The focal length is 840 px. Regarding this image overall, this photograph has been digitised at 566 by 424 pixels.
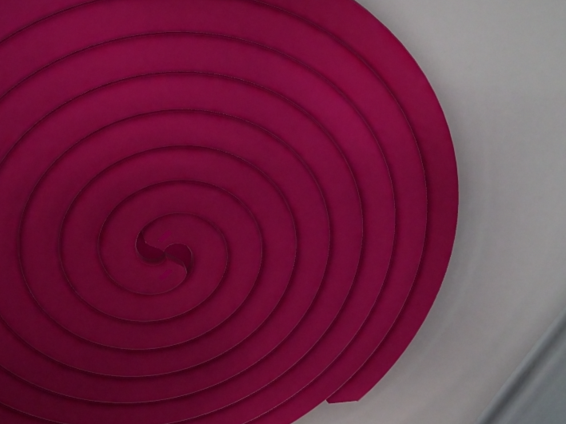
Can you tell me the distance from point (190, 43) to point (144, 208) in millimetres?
34

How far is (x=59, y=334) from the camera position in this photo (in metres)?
0.17

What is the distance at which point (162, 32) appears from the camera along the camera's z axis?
14.7 cm

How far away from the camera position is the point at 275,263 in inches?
6.93

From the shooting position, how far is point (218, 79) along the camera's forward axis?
0.501 ft

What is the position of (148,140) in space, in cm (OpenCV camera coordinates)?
(-2.5, -1.3, 15.5)

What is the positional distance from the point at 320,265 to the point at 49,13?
0.246 ft

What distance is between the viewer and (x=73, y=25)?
5.57 inches

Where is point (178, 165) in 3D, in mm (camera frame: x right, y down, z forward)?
(-20, -9, 159)

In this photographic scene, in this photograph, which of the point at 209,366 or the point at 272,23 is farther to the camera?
the point at 209,366

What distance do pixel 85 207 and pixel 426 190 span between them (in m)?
0.07

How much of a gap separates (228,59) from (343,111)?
0.03 metres

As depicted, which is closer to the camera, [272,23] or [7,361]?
[272,23]

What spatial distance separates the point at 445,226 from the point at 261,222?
0.137 ft

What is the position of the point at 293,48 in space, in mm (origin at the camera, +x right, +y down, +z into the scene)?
(2, -30, 153)

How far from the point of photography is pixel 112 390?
18.2 centimetres

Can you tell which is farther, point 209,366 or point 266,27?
point 209,366

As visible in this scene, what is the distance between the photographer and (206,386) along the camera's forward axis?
188 mm

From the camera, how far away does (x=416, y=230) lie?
0.18 metres

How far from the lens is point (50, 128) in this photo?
14.9cm
